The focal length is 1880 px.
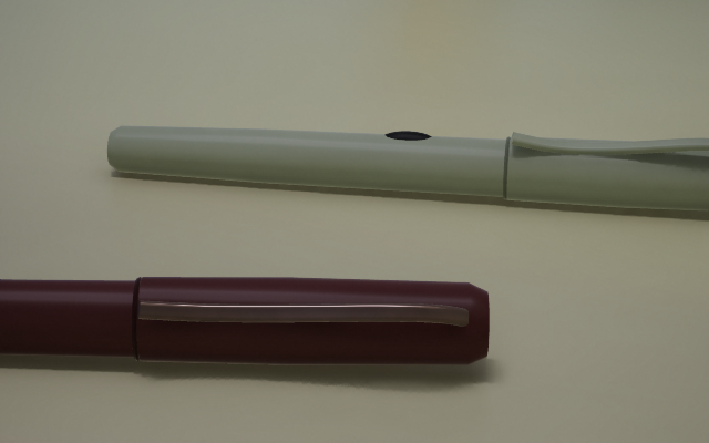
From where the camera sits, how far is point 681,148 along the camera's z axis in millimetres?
381

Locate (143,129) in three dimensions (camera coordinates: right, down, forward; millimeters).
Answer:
(-45, -20, 401)

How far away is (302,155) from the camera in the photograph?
39.3cm

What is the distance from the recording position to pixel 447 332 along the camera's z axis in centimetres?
29.1

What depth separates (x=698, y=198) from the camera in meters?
0.383

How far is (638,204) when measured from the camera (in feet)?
1.270

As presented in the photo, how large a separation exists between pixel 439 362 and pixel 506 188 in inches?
3.94

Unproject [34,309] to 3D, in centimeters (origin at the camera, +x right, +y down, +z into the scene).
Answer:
(-5.0, 1.4, 29.2)

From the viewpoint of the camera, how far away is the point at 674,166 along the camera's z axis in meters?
0.383

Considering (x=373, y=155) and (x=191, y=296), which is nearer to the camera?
(x=191, y=296)

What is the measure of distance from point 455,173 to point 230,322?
10.9 centimetres

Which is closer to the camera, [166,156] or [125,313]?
[125,313]

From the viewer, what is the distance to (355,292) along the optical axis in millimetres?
293

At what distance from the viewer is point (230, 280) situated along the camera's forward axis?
0.295m
